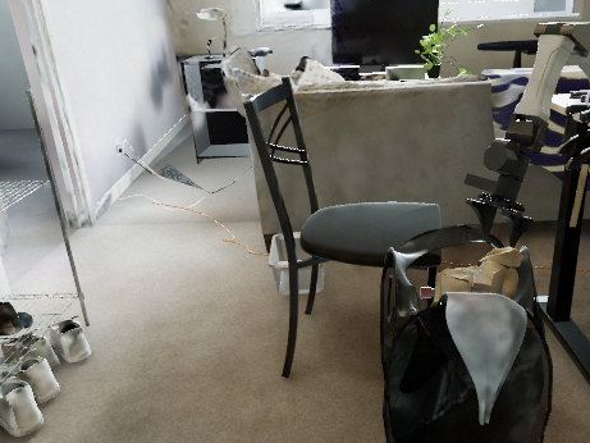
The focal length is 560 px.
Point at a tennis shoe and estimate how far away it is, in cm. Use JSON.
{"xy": [12, 409], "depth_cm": 162.8}
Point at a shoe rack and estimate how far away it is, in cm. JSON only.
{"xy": [28, 94], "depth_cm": 183.5}
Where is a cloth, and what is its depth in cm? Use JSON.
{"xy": [498, 329], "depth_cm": 113.0}
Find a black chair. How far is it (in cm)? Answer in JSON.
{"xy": [358, 238], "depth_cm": 169.6}
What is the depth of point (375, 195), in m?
2.565
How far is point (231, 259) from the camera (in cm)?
270.7
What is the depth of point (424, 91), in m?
2.293
